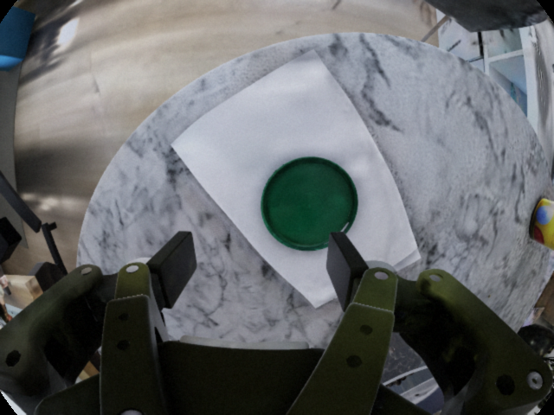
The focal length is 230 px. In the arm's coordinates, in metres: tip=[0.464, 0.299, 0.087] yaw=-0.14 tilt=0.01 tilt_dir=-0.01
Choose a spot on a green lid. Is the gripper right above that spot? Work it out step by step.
Green lid: at (315, 191)
Where the gripper would land: (266, 202)
Error right in the picture ~ 0.042 m
Error up in the picture ~ 0.011 m
Picture right, in the arm's axes = (cos(yaw), sin(yaw)) = (cos(-0.14), sin(-0.14)) = (0.990, -0.140)
Picture up, in the arm's axes = (-sin(yaw), cos(yaw)) = (0.140, 0.990)
Move = error right * picture right + error up * picture up = 0.042 * (0.990, -0.140) + 0.011 * (0.140, 0.990) = (0.043, 0.005) m
New position = tip + move = (0.464, 0.299) + (0.043, 0.005) = (0.507, 0.304) m
Length of the move = sqrt(0.043**2 + 0.005**2) = 0.043 m
Lined up (within 0.02 m)? 0.043 >= 0.02, so no
